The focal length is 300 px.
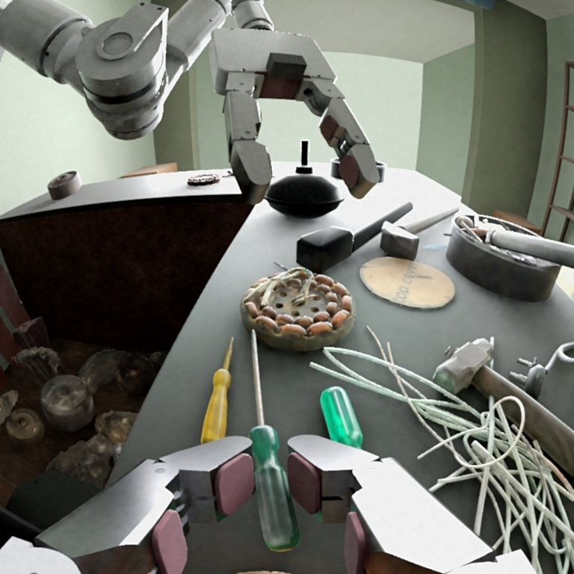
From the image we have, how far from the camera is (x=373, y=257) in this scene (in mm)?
490

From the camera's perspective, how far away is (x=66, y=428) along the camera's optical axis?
84.4 centimetres

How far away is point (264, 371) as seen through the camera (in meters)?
0.276

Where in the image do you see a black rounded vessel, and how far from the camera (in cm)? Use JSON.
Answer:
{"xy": [303, 192], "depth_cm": 58.8}

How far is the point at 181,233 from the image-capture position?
38.77 inches

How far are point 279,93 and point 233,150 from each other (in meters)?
0.140

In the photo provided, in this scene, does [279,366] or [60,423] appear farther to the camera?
[60,423]

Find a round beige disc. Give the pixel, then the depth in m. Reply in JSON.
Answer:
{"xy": [404, 276], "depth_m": 0.426}

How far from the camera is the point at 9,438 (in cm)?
76.8

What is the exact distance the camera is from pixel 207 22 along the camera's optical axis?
0.292 metres

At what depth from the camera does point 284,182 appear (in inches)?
24.09

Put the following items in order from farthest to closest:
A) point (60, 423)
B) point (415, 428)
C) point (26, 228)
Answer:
point (26, 228), point (60, 423), point (415, 428)

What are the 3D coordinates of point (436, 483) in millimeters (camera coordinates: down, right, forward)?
(147, 112, 168)

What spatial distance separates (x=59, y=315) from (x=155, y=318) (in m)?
0.656

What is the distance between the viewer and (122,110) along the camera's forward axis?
236 millimetres

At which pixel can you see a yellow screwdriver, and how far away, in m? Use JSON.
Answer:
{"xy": [215, 412], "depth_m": 0.215}

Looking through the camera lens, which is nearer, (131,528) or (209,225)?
(131,528)

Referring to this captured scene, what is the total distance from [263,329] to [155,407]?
131mm

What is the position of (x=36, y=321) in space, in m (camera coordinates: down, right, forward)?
(0.175, -1.288, 1.137)

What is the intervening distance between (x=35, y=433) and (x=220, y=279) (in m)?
1.153

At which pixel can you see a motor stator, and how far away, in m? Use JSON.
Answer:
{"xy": [274, 308], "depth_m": 0.327}
